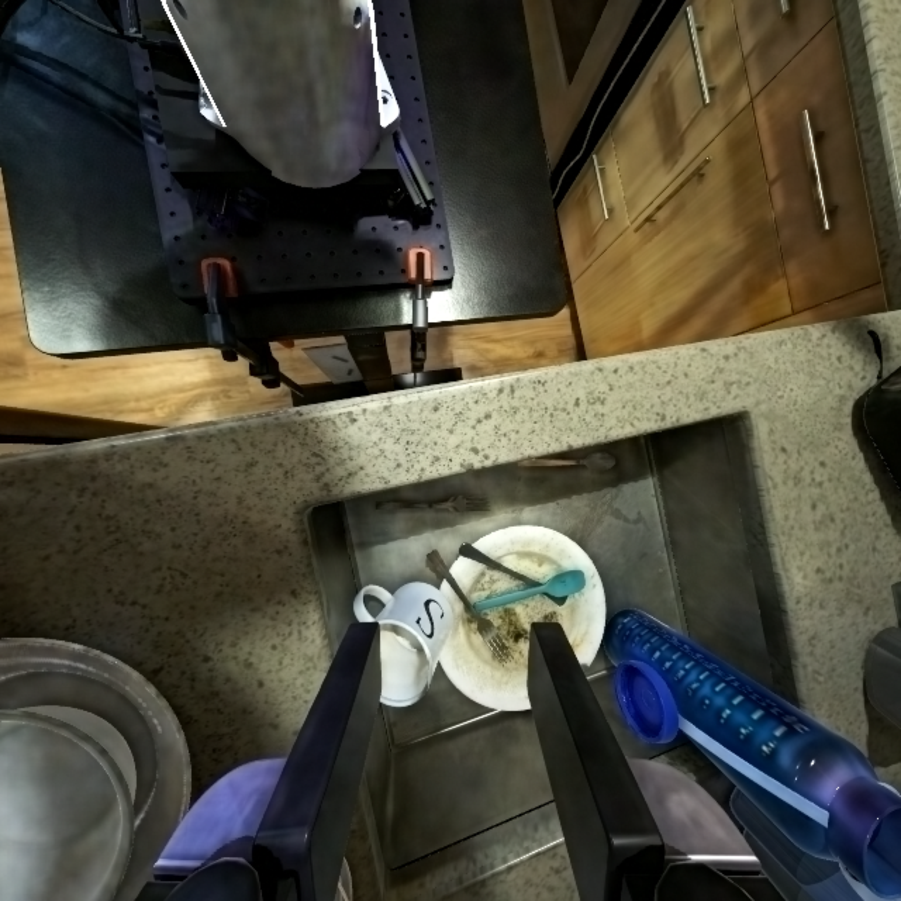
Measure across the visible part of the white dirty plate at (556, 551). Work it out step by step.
True size ≈ 27.6 cm
Edges: (522, 525), (522, 710)
Size in pixels = 710 - 525 = 185 px
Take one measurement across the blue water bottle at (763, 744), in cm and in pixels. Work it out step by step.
True size ≈ 9.5 cm
Edges: (736, 786), (791, 704)
Size in pixels = √((791 - 736)² + (786 - 704)²) = 99 px
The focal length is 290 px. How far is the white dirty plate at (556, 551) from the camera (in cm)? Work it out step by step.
Distance = focal length · true size / size in pixels = 290 · 27.6 / 185 = 43.3 cm
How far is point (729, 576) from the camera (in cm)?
41.7
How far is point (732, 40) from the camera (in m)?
0.567
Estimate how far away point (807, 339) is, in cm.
36.2
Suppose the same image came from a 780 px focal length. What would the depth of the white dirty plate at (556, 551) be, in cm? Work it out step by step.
Distance = focal length · true size / size in pixels = 780 · 27.6 / 185 = 116.4 cm
